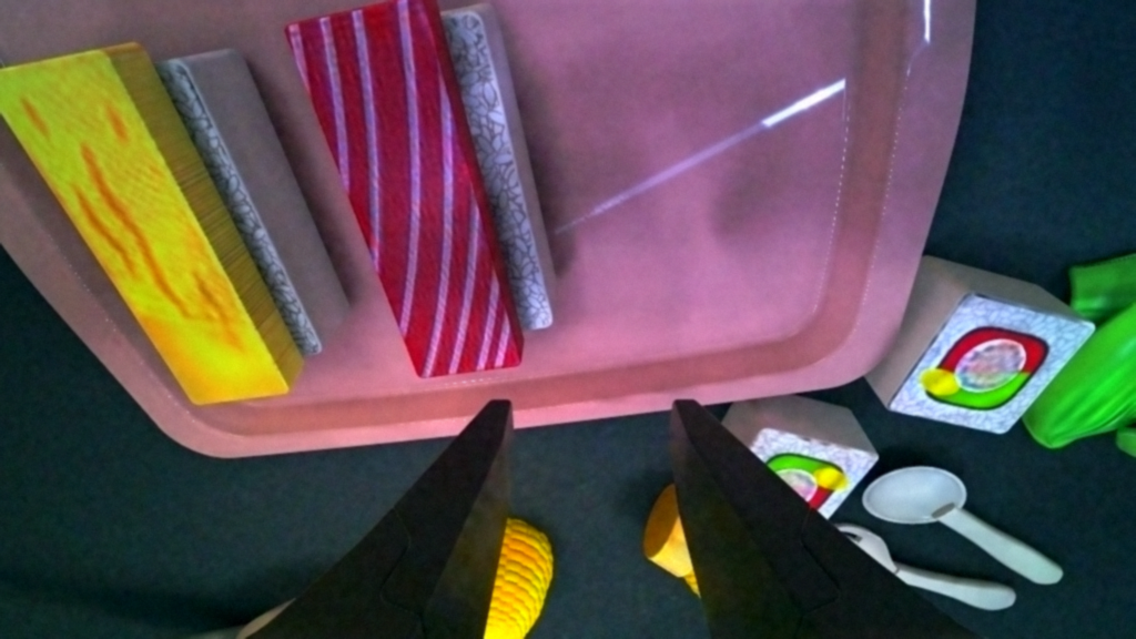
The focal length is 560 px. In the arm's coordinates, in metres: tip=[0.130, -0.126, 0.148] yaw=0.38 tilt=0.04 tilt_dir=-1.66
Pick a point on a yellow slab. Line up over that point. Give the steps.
Yellow slab: pixel (140, 239)
Where the gripper would land: (588, 294)
Error right in the picture ≈ -0.092 m
Error up in the picture ≈ 0.030 m
Picture right, in the arm's axes = (cos(yaw), sin(yaw)) = (cos(0.38), sin(0.38)) = (0.929, 0.371)
Picture up, in the arm's axes = (-sin(yaw), cos(yaw)) = (-0.371, 0.929)
Move = error right × picture right + error up × picture up = -0.092 × (0.929, 0.371) + 0.030 × (-0.371, 0.929) = (-0.097, -0.006) m
Goal = tip + move = (0.130, -0.126) + (-0.097, -0.006) = (0.033, -0.132) m
Distance to move = √((-0.097)² + (-0.006)²) = 0.097 m
Already lined up (within 0.02 m)? 0.097 ≥ 0.02, so no
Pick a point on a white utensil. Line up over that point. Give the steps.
White utensil: pixel (892, 489)
Where the gripper would land: (588, 294)
Error right in the picture ≈ 0.105 m
Error up in the picture ≈ -0.074 m
Picture right, in the arm's axes = (cos(yaw), sin(yaw)) = (cos(0.38), sin(0.38)) = (0.929, 0.371)
Picture up, in the arm's axes = (-sin(yaw), cos(yaw)) = (-0.371, 0.929)
Move = error right × picture right + error up × picture up = 0.105 × (0.929, 0.371) + (-0.074) × (-0.371, 0.929) = (0.125, -0.030) m
Goal = tip + move = (0.130, -0.126) + (0.125, -0.030) = (0.255, -0.156) m
Distance to move = √(0.125² + (-0.030)²) = 0.129 m
Already lined up (within 0.02 m)? 0.129 ≥ 0.02, so no
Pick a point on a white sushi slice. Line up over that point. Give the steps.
White sushi slice: pixel (957, 365)
Where the gripper would land: (588, 294)
Error right in the picture ≈ 0.094 m
Error up in the picture ≈ -0.008 m
Picture right, in the arm's axes = (cos(yaw), sin(yaw)) = (cos(0.38), sin(0.38)) = (0.929, 0.371)
Picture up, in the arm's axes = (-sin(yaw), cos(yaw)) = (-0.371, 0.929)
Move = error right × picture right + error up × picture up = 0.094 × (0.929, 0.371) + (-0.008) × (-0.371, 0.929) = (0.090, 0.027) m
Goal = tip + move = (0.130, -0.126) + (0.090, 0.027) = (0.220, -0.099) m
Distance to move = √(0.090² + 0.027²) = 0.094 m
Already lined up (within 0.02 m)? 0.094 ≥ 0.02, so no
